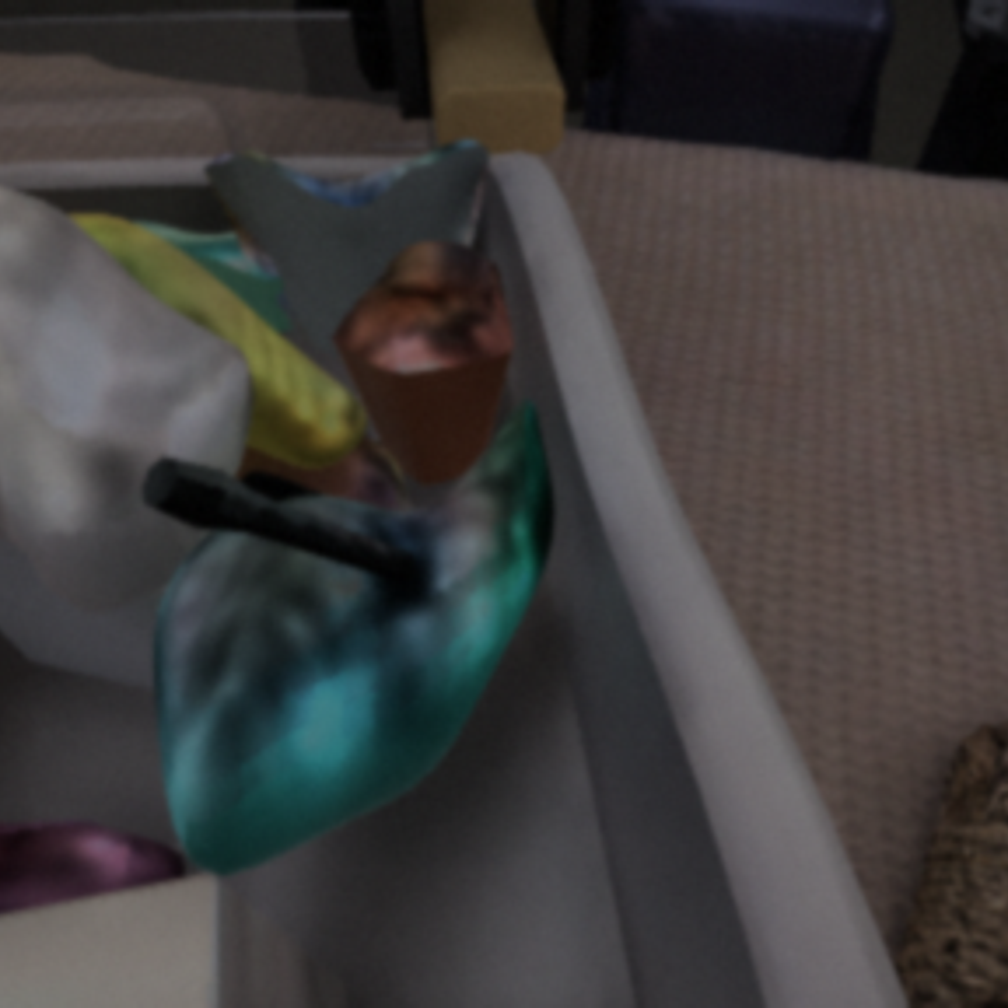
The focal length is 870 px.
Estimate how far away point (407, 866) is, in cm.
10.1
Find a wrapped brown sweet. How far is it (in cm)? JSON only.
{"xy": [432, 334], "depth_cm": 11.3}
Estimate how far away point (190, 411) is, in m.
0.078
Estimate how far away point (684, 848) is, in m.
0.062
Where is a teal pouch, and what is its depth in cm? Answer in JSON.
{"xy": [302, 638], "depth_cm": 6.9}
